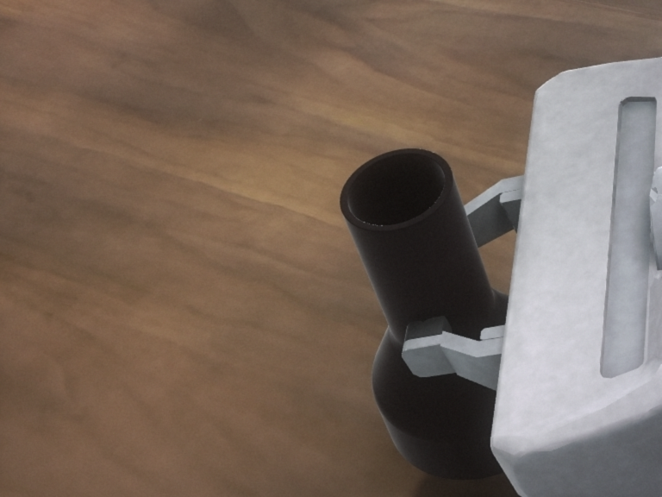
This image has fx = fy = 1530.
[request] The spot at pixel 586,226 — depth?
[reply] About 22.7 inches
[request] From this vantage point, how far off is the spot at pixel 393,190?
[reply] About 23.7 inches
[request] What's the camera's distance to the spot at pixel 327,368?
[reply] About 29.8 inches
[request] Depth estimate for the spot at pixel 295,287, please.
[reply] About 31.8 inches
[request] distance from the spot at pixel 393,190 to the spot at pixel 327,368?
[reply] About 7.0 inches
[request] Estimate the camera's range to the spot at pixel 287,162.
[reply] About 34.8 inches
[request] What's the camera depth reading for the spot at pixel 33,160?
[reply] About 38.3 inches
